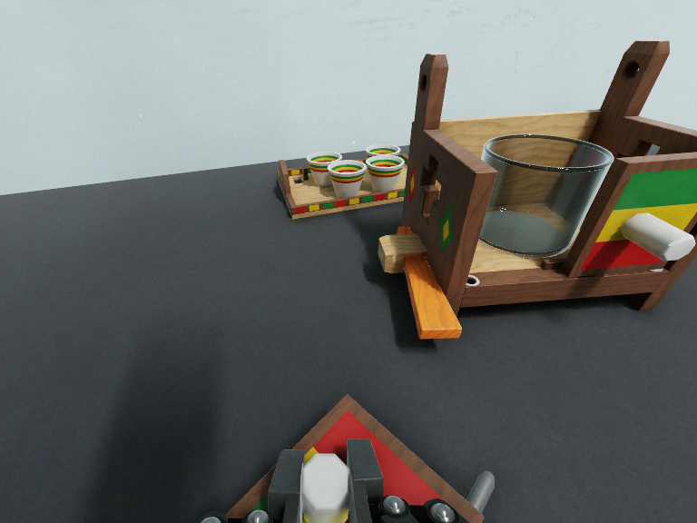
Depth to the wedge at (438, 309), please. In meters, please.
0.17 metres
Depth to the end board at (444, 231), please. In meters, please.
0.18 metres
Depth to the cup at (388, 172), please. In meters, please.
0.32 metres
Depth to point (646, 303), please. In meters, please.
0.21 metres
